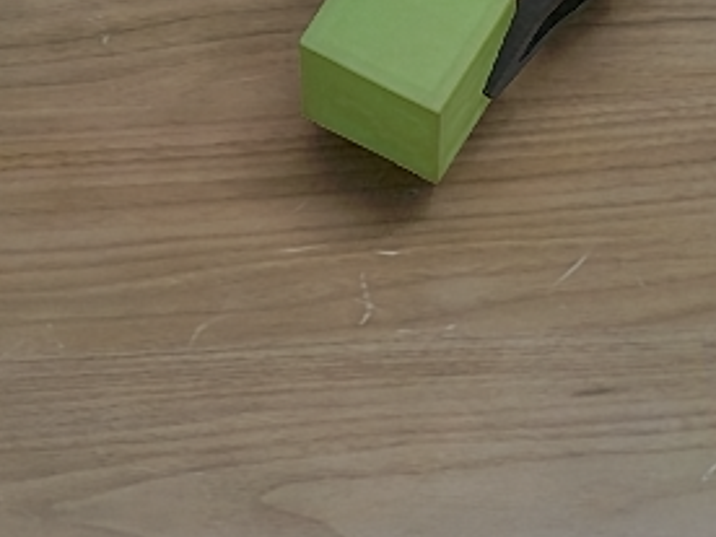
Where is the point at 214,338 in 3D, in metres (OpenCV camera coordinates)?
(-0.050, 0.024, 1.444)

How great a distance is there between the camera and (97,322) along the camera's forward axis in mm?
1448

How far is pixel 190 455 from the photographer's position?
1.425m

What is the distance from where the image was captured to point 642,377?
1434 millimetres

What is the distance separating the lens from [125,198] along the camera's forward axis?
146.8cm

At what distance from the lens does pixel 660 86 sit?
1.482 m

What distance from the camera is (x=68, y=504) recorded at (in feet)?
4.653

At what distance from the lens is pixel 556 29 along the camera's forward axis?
1.461 m

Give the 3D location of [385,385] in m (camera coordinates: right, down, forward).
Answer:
(0.009, 0.040, 1.435)

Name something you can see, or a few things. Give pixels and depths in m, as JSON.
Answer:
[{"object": "green block", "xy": [437, 55], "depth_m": 1.408}]

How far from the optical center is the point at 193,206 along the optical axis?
57.73 inches
